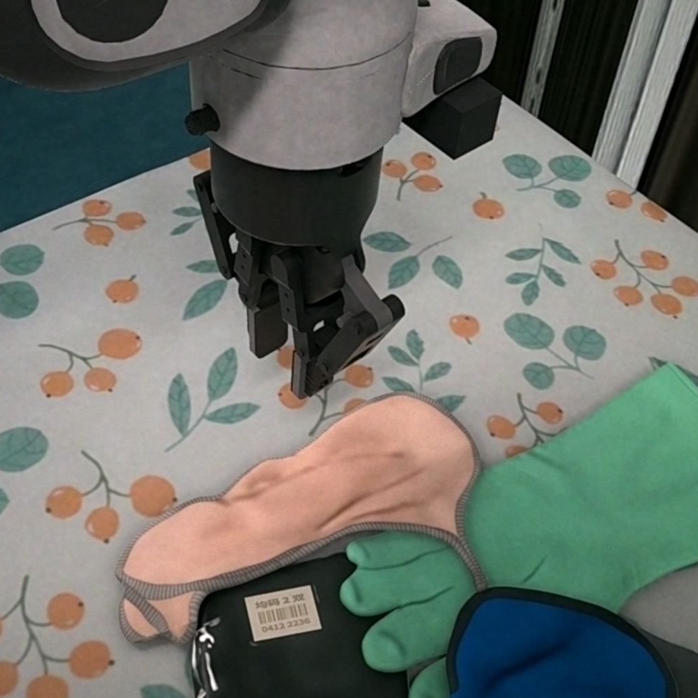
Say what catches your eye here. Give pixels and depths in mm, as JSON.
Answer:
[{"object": "pink cloth", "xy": [409, 426], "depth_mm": 602}]

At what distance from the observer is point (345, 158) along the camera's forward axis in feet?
1.256

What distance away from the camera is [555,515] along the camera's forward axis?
56.5 centimetres

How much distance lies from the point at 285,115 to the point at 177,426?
0.938 ft

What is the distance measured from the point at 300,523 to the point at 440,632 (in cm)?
9.9

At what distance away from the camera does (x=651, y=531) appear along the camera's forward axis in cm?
56.1

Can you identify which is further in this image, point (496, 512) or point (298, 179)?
point (496, 512)

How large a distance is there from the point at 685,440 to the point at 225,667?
1.014 feet

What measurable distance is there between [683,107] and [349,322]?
25.59 inches

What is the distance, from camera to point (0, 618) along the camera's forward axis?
0.516 m

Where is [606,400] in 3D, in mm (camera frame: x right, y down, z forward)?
(165, 33, 631)

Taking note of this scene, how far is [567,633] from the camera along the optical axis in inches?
20.09

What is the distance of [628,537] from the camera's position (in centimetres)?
55.8

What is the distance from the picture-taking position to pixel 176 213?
0.729 m

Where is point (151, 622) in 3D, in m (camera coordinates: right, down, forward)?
(-0.102, 0.142, 0.511)

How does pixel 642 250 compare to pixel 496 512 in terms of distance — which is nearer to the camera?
pixel 496 512

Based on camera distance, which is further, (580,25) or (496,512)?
(580,25)

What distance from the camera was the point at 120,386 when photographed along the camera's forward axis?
62.0 centimetres
